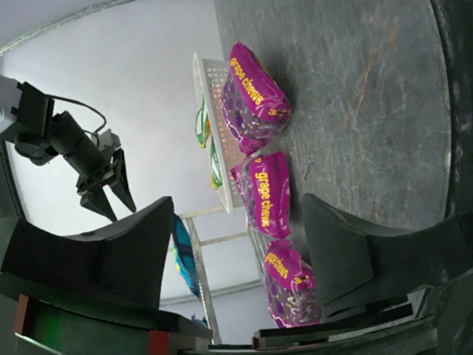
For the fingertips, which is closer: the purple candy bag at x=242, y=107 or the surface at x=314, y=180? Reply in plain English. The surface at x=314, y=180 is the nearer one.
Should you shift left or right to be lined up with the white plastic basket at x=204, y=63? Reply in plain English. Left, no doubt.
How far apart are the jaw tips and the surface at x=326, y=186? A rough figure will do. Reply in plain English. Distance is 16 cm.
